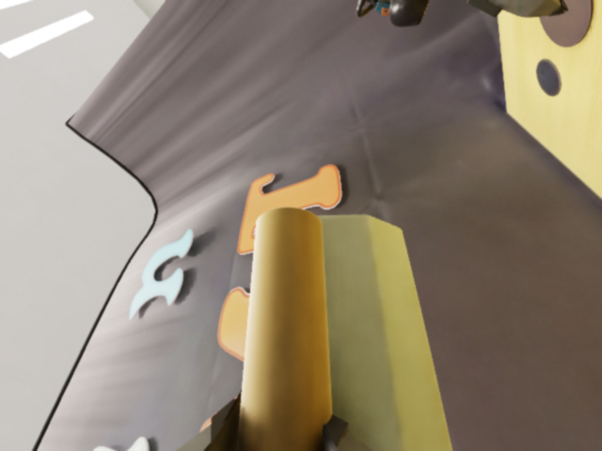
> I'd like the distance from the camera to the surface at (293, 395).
0.057 m
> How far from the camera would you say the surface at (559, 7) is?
0.243 m
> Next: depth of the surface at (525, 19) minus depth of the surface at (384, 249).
0.279 m
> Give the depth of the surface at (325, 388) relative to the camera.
0.062 m
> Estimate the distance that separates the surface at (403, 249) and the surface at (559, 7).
0.307 m
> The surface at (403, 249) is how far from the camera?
0.130 m
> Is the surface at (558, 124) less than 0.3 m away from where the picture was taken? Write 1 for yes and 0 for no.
0
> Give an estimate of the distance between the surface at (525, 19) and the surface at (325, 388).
0.595 m
